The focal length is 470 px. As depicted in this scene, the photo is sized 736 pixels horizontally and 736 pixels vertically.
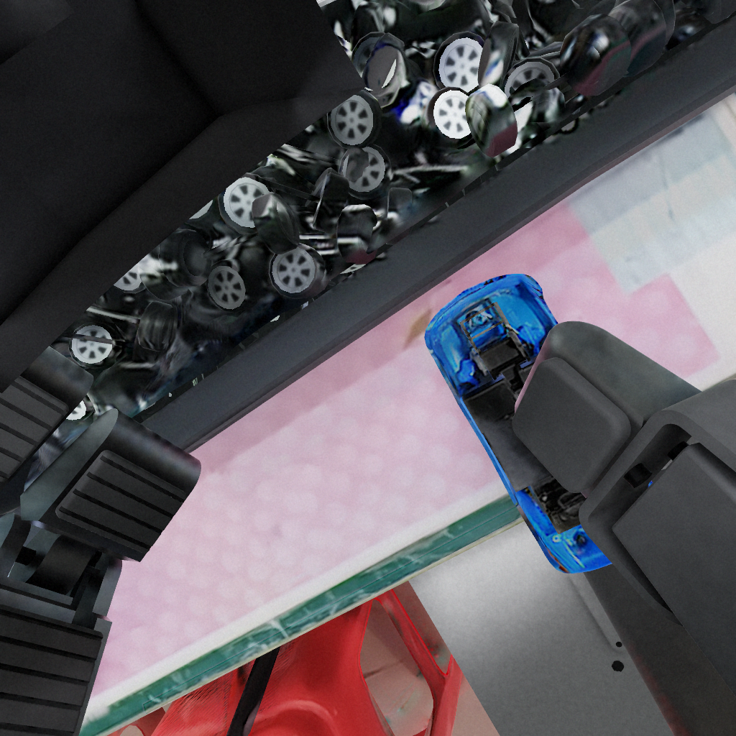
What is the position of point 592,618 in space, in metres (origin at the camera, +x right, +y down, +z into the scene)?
(0.256, 0.286, 0.532)

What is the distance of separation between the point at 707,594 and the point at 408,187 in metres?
0.146

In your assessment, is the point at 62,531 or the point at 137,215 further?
the point at 62,531

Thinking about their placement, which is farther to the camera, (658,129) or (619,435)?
(658,129)

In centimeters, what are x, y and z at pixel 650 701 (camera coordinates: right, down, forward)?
(31.9, 37.6, 52.6)

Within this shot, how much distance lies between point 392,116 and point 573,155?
0.224 ft

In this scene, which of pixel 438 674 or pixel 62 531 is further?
pixel 438 674

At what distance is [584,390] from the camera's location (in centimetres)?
7.4

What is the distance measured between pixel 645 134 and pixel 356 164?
9.2cm

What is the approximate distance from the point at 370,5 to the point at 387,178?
5.7 centimetres

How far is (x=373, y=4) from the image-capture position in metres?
0.163

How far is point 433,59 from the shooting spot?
170 mm

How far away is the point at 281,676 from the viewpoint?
576 millimetres

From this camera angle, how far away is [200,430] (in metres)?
0.160

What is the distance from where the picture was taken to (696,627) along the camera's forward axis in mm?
67

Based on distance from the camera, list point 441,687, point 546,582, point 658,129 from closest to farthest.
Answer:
1. point 658,129
2. point 546,582
3. point 441,687

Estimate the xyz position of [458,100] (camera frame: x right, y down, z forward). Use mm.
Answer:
(32, -94, 164)

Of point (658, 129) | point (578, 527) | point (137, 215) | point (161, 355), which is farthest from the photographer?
point (578, 527)

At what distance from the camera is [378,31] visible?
168 mm

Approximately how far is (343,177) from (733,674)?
0.155 m

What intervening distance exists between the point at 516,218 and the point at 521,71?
61 millimetres

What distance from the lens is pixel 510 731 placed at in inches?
21.92

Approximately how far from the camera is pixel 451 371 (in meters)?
0.221
